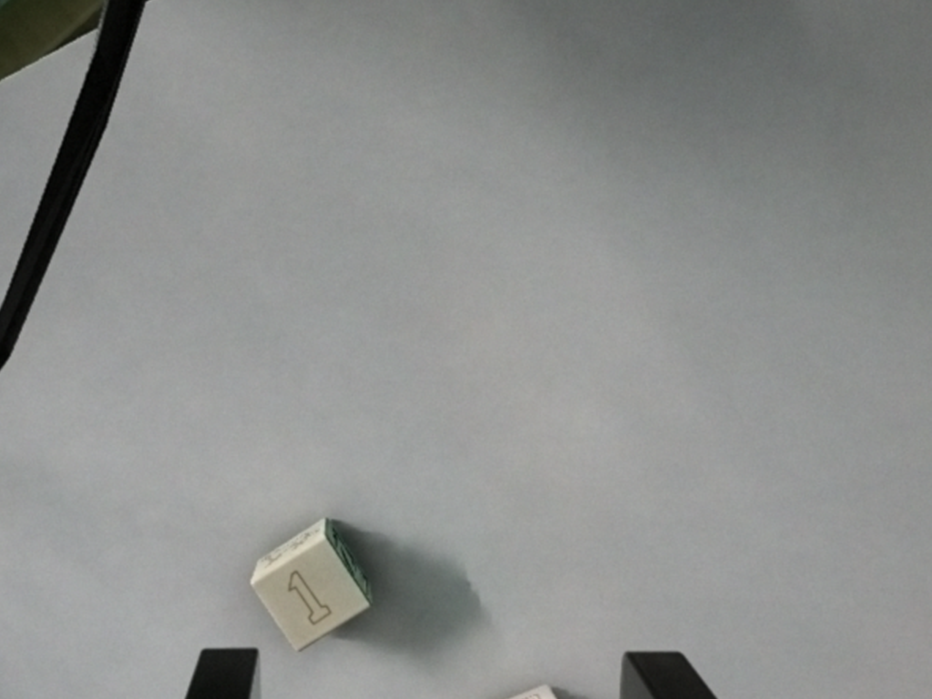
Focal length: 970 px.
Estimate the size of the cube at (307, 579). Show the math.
True span ≈ 3.6 cm
Opposite edges: (285, 544), (338, 627)
Span in the image = √((338 - 285)² + (627 - 544)²) = 98 px
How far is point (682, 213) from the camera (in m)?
0.340
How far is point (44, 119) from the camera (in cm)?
33.3
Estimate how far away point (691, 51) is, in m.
0.333
